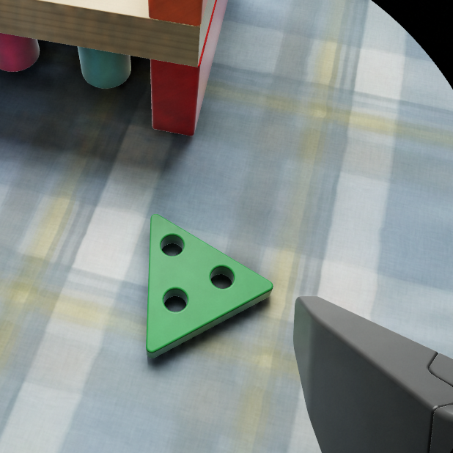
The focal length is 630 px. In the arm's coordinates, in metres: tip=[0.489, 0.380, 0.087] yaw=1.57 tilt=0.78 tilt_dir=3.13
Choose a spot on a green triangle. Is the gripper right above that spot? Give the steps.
Green triangle: at (214, 302)
Spot straight below the gripper: (137, 421)
Gap right in the image: about 0.027 m
Gap up in the image: about 0.039 m
Image right, in the arm's axes = (cos(yaw), sin(yaw)) = (cos(1.57), sin(1.57)) = (0.001, 1.000)
Image up, in the arm's axes = (-sin(yaw), cos(yaw)) = (-1.000, 0.001)
Move = gap right * image right + gap up * image up = 0.027 * (0.001, 1.000) + 0.039 * (-1.000, 0.001) = (-0.039, 0.027) m
Target = tip + move = (0.489, 0.380) + (-0.039, 0.027) = (0.450, 0.407) m
Distance to move = sqrt((-0.039)^2 + 0.027^2) = 0.047 m
Lined up (within 0.02 m)? 0.047 >= 0.02, so no
